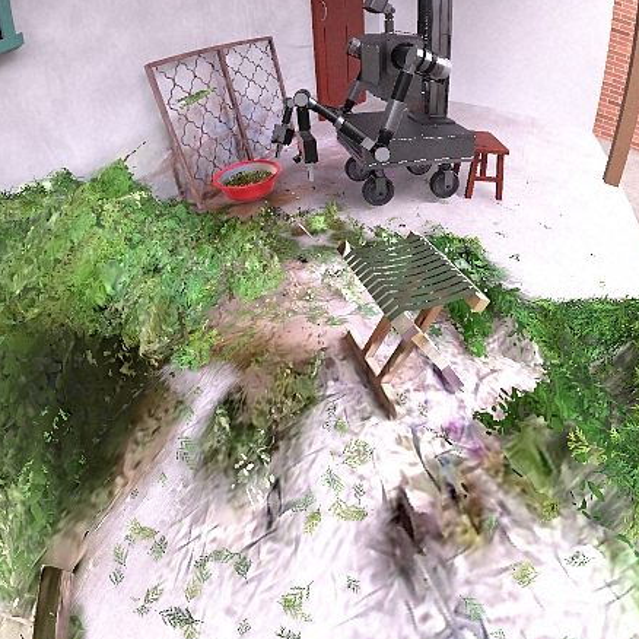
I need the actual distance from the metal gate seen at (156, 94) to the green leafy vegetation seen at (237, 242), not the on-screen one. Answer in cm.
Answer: I'd say 90 cm.
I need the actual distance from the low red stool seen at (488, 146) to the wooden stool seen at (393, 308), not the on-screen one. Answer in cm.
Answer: I'd say 139 cm.
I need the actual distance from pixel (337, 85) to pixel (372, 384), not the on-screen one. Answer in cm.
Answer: I'd say 307 cm.
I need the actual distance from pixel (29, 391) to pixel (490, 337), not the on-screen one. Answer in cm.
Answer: I'd say 137 cm.
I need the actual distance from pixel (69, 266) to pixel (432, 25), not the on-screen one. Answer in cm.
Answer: I'd say 169 cm.
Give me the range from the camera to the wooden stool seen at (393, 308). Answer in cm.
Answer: The wooden stool seen at (393, 308) sits about 76 cm away.
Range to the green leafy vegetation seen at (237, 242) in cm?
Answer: 153 cm, roughly.
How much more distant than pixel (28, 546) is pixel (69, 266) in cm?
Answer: by 34 cm
